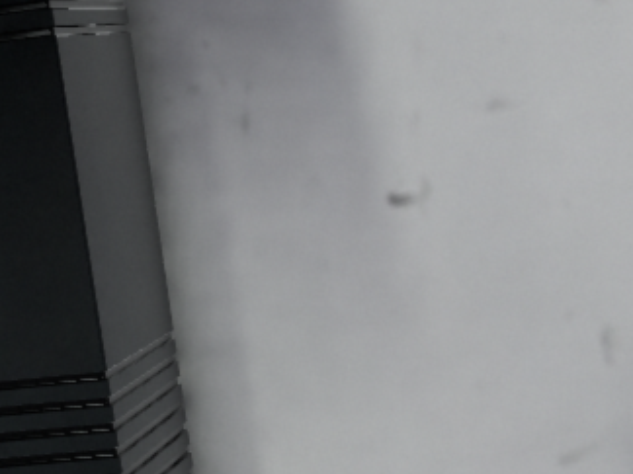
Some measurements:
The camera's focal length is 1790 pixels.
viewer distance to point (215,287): 229 mm
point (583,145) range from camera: 217 mm
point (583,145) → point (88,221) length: 61 mm
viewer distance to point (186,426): 232 mm
